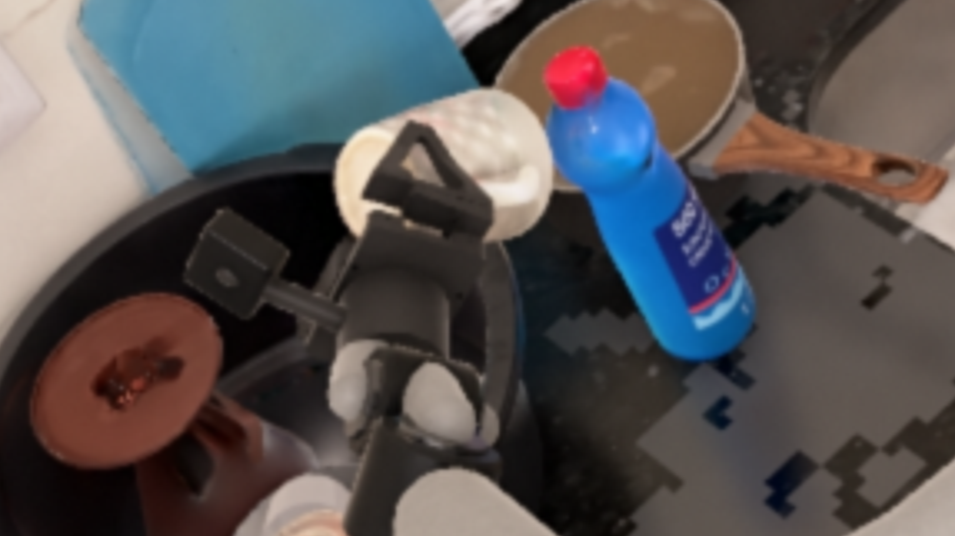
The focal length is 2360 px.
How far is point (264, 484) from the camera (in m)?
1.545
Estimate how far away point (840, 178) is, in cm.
141.1
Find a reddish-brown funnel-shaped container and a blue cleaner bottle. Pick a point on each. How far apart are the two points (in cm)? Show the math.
Reddish-brown funnel-shaped container: pixel (98, 407), depth ~ 149.3 cm
Blue cleaner bottle: pixel (703, 304), depth ~ 145.8 cm
Offset across the image ~ 38.2 cm
Depth offset = 149.3 - 145.8 = 3.5 cm
Straight-line distance = sqrt(offset across the image**2 + depth offset**2) = sqrt(38.2**2 + 3.5**2) = 38.4 cm
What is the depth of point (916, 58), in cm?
165.2
